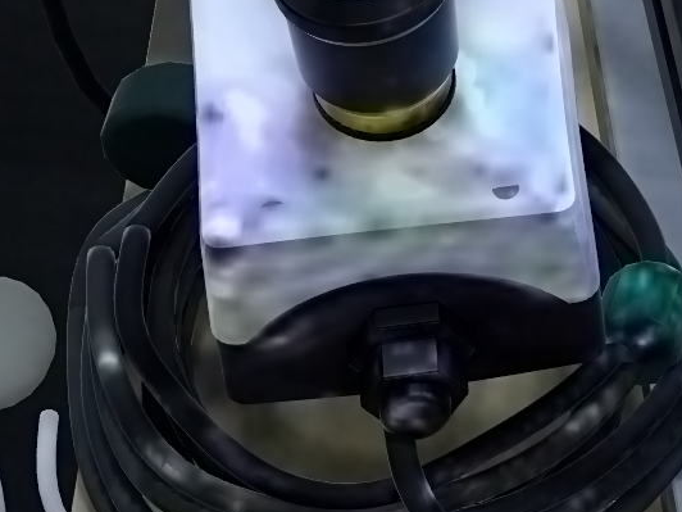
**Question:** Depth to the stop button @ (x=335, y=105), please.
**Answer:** 1040 mm

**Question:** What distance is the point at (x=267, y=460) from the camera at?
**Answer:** 1108 mm

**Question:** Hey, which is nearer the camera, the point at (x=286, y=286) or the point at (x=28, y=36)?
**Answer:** The point at (x=286, y=286)

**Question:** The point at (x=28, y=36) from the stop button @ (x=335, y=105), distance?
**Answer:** 1398 mm

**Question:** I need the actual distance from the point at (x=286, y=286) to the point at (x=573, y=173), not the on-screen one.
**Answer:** 62 mm

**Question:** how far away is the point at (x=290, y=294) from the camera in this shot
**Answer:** 1051 mm

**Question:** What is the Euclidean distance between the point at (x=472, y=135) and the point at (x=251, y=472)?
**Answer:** 85 mm

